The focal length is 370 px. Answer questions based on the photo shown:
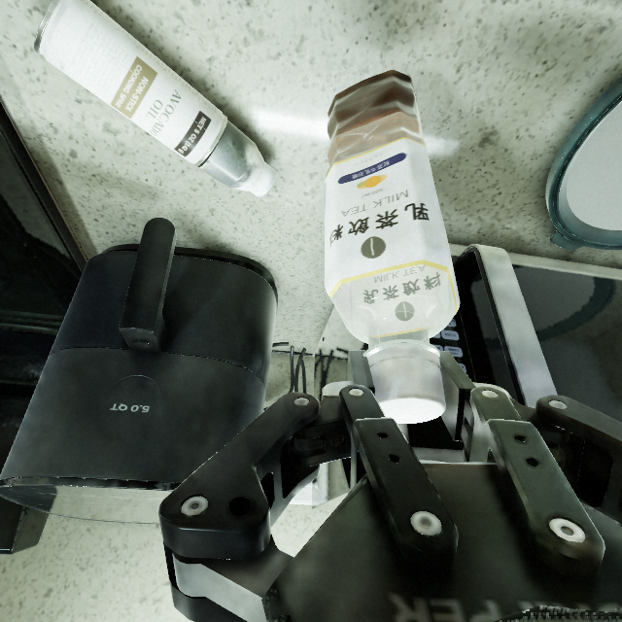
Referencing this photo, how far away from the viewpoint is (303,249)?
0.48 metres

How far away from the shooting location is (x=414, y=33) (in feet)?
0.92

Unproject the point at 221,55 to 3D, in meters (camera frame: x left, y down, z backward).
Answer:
(0.072, -0.206, -0.298)

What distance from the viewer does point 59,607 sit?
19.28 inches

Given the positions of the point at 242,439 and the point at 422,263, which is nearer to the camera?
the point at 242,439

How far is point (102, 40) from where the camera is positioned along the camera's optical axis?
0.26 meters

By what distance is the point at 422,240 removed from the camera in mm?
154

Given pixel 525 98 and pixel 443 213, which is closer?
pixel 525 98

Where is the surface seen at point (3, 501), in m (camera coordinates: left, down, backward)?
(0.365, 0.225, -0.439)

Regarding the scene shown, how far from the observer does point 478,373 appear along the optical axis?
13.21 inches

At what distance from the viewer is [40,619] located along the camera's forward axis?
1.577 feet

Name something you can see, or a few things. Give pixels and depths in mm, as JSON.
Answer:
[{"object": "black air fryer", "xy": [173, 350], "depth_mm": 402}, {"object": "bottle", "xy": [404, 257], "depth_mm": 154}]

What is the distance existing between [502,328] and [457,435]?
0.718 ft

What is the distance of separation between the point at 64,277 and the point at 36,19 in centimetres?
28.1

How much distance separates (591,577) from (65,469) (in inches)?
15.36

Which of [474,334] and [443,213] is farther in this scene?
[443,213]

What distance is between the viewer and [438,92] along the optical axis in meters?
0.32
